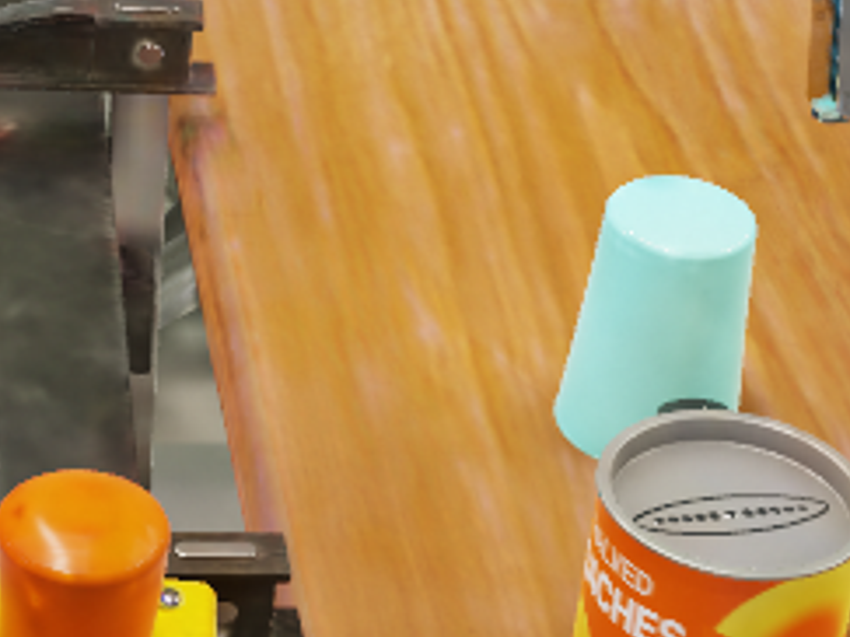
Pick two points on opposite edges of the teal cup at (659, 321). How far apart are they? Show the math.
Real span: about 4.3 cm
Edge pixels: (584, 302), (744, 344)
Span in the image = sqrt((744 - 584)^2 + (344 - 302)^2) = 165 px
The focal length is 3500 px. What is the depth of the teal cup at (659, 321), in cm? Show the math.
Depth = focal length * real span / span in the image = 3500 * 4.3 / 165 = 91.2 cm
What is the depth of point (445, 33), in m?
1.119
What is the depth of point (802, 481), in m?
0.841
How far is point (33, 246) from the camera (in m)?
1.009
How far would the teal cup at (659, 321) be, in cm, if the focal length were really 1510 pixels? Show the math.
Depth = focal length * real span / span in the image = 1510 * 4.3 / 165 = 39.4 cm
